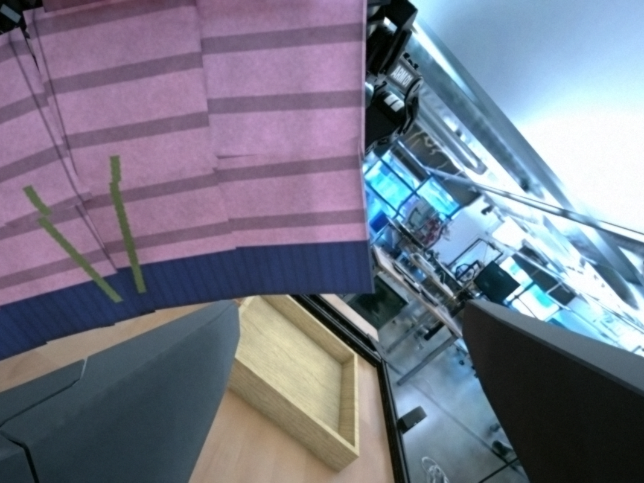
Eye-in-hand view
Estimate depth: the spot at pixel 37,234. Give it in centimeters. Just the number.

17.7

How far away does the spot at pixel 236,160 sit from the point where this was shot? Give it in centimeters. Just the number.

15.7

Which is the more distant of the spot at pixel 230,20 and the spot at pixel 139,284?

spot at pixel 139,284

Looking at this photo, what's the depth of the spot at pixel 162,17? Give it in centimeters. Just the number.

14.9

